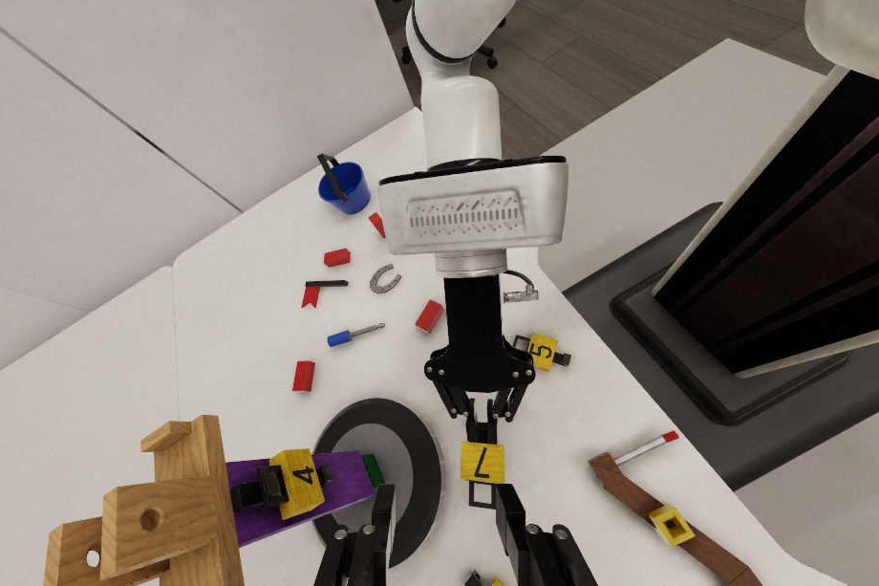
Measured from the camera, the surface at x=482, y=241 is 16 cm away.
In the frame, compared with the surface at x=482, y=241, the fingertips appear lower.
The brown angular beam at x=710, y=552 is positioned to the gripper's right.
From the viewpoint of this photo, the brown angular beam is 25 cm away.
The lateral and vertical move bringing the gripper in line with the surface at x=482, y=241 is 2 cm to the right and 12 cm up.
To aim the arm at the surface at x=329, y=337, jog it 14 cm to the left and 2 cm up.
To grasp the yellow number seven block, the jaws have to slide right.
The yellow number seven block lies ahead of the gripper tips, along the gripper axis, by 13 cm.
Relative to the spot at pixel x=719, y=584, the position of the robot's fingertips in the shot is higher.
